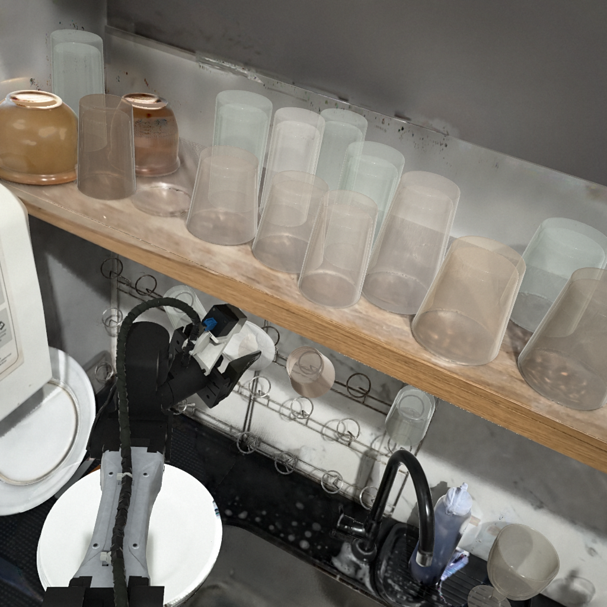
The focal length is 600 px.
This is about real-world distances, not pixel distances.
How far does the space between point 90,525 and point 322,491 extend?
16.64 inches

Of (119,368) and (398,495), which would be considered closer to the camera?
(119,368)

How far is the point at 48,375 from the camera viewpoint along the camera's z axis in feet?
2.85

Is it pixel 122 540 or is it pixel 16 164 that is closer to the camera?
pixel 122 540

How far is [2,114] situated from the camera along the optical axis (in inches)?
27.92

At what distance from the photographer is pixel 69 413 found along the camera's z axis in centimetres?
103.8

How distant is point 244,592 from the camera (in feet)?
3.72

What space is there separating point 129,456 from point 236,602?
0.66m

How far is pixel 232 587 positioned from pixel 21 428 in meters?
0.49

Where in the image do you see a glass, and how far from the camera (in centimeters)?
(406, 426), 86.6 centimeters

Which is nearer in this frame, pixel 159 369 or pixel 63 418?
pixel 159 369

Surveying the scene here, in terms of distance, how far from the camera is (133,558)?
1.677ft

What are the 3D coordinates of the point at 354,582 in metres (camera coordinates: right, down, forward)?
(0.087, 0.472, 1.021)

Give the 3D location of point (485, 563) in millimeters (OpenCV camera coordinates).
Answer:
(325, 464, 1079)

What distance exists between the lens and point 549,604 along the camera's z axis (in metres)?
1.05

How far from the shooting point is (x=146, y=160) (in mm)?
797

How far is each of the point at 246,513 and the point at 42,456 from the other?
365mm

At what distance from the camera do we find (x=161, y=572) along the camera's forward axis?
3.066 ft
